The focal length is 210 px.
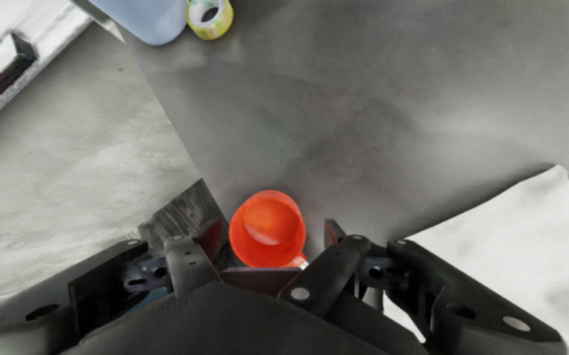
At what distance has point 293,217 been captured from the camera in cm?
17.2

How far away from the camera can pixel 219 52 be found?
213 millimetres

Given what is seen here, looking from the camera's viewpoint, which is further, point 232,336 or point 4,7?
point 4,7

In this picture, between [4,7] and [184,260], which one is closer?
[184,260]

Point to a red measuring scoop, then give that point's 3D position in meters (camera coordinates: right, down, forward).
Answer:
[253,228], at (-0.026, 0.043, 0.174)

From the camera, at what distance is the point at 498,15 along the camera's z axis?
0.160 metres

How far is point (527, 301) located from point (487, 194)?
0.234ft

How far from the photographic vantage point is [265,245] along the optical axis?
6.88 inches

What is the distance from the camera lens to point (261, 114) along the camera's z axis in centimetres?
19.5

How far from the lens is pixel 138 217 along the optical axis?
1145 mm

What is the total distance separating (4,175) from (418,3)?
910 millimetres

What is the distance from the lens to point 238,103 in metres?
0.202

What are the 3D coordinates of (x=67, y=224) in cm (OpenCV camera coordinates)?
(-88.2, 19.1, 84.1)

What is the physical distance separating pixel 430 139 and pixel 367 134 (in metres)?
0.046

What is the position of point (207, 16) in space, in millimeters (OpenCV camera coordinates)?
(-83, -173, 222)

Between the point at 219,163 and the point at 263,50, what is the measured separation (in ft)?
0.390

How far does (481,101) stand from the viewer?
0.513ft
